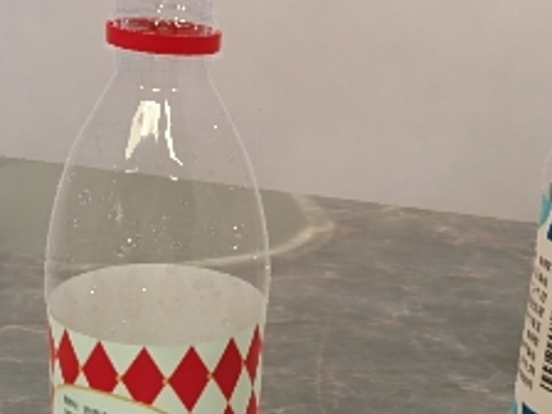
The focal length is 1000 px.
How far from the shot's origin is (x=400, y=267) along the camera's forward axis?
577 millimetres

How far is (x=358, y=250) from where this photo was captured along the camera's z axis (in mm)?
601

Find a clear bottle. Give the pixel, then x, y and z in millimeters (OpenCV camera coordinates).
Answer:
(151,173), at (-29, -8, 257)

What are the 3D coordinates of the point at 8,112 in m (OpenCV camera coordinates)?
(-0.181, -0.064, 0.758)

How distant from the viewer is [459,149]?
0.70 meters

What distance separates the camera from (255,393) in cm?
28.9

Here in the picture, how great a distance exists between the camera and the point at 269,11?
70.3cm

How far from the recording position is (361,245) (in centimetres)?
61.0

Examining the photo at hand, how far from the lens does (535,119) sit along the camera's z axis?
68.7 centimetres

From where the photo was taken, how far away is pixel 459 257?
1.967ft

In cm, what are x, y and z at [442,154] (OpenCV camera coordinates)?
(11.7, -3.8, 70.6)
